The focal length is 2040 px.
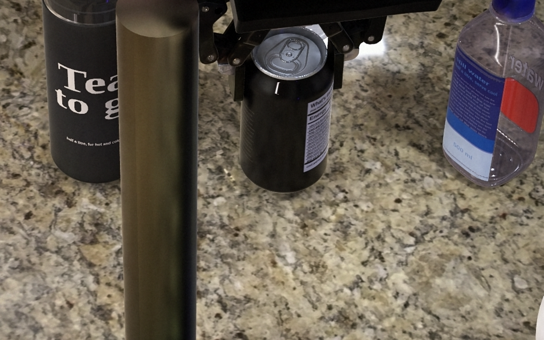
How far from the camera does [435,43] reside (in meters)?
1.657

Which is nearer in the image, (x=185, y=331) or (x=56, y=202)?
(x=185, y=331)

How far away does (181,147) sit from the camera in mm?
712

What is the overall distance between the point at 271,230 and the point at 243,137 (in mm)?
72

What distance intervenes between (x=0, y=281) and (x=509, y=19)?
1.339 ft

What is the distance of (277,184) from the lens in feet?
4.941

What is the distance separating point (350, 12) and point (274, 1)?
49 mm

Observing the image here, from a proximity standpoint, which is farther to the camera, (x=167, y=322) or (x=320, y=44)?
(x=320, y=44)

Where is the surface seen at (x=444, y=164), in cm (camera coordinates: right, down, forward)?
(13.2, -0.4, 156.5)

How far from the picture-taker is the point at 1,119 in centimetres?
158.0

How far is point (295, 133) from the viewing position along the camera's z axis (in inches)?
57.73

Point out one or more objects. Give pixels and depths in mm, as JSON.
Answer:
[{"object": "transparent bottle", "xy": [473, 132], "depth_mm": 1508}]

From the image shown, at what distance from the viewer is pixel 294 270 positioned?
1.487m

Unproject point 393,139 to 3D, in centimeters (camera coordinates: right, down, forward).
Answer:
(9.4, -2.4, 158.1)

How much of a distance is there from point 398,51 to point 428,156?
11.7 centimetres

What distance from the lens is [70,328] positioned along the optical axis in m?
1.442

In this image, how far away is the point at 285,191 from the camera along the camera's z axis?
4.957 feet
